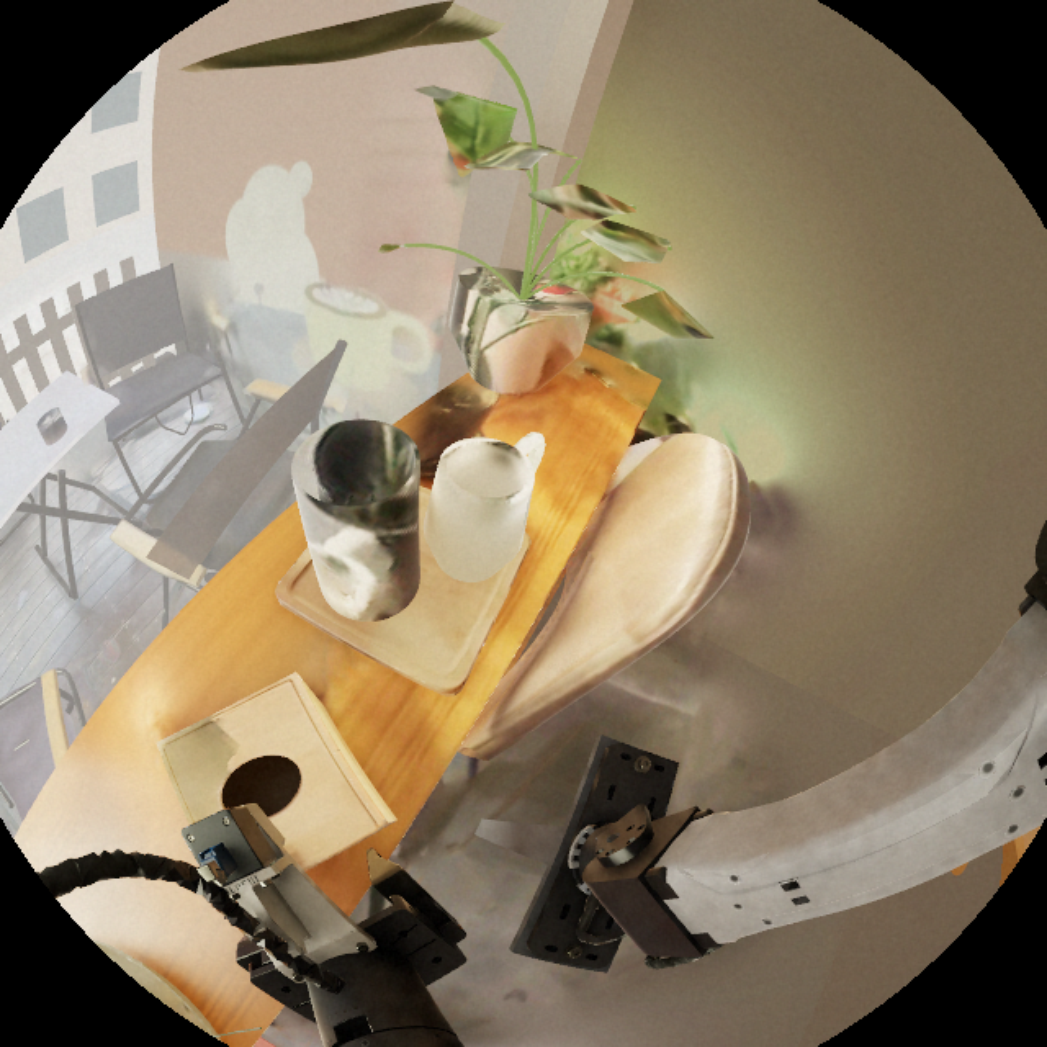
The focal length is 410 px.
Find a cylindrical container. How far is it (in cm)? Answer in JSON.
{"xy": [373, 470], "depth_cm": 33.2}
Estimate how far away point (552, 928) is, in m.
0.204
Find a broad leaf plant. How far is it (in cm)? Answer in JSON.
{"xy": [494, 308], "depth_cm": 50.6}
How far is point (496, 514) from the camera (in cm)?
31.9
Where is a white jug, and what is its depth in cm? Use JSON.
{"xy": [475, 547], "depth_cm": 34.1}
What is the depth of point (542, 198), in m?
0.278
